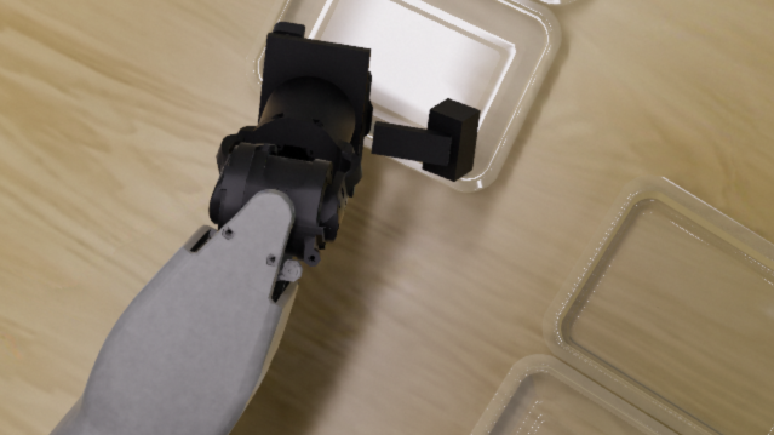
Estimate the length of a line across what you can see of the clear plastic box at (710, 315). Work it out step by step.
Physical size ≈ 13.5 cm
Opposite edges: (650, 415), (760, 236)
Size in pixels = √((760 − 650)² + (415 − 236)²) = 210 px
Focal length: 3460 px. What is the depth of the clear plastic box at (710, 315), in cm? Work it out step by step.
Distance from the camera = focal length × physical size / size in pixels = 3460 × 13.5 / 210 = 222.4 cm
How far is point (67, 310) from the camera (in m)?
2.29
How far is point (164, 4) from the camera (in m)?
2.33
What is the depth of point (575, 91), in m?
2.31
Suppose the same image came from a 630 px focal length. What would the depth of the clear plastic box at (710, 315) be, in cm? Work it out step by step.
Distance from the camera = focal length × physical size / size in pixels = 630 × 13.5 / 210 = 40.5 cm
